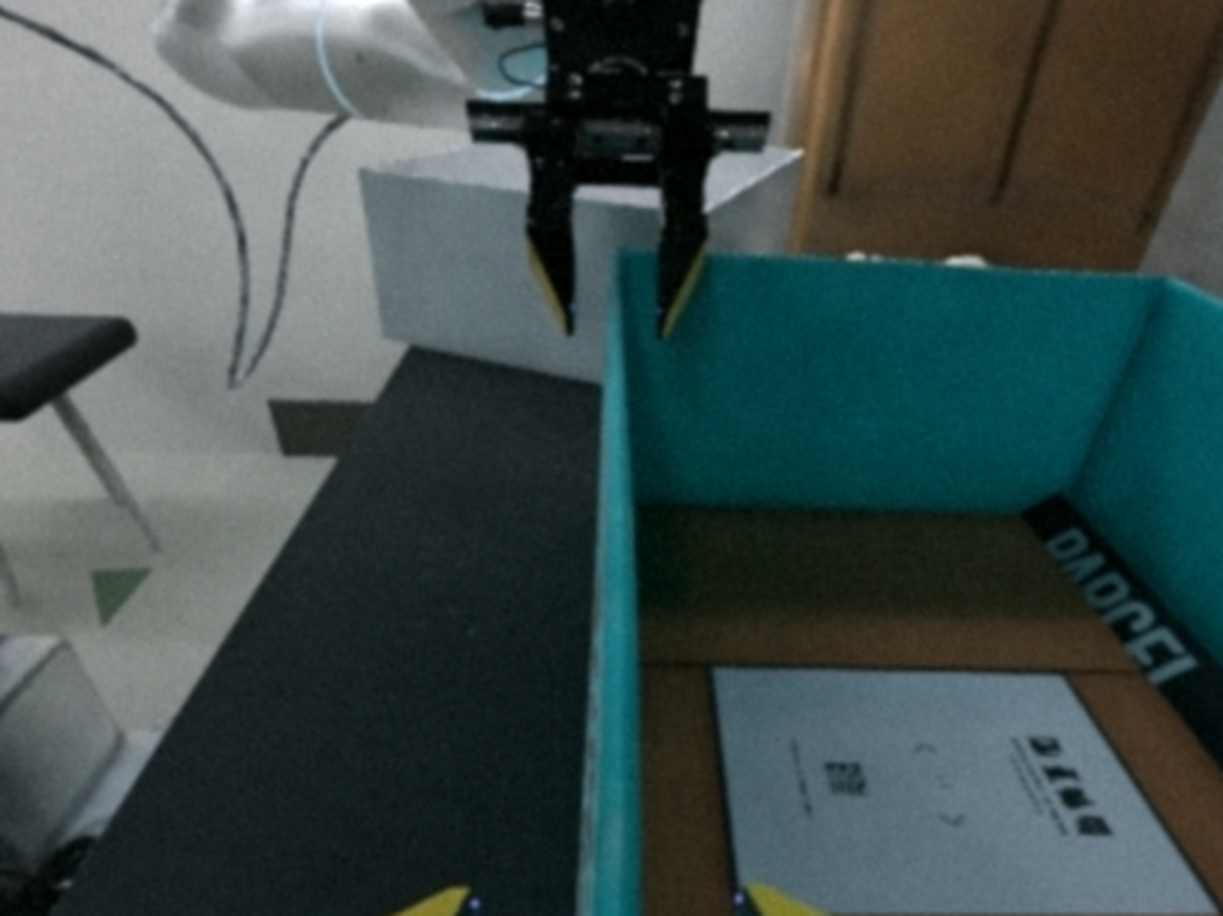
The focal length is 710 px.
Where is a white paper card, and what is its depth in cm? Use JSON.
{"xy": [803, 785], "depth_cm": 27.3}
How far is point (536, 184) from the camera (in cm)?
30.5
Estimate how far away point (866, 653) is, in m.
0.336
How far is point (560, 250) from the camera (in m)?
0.292
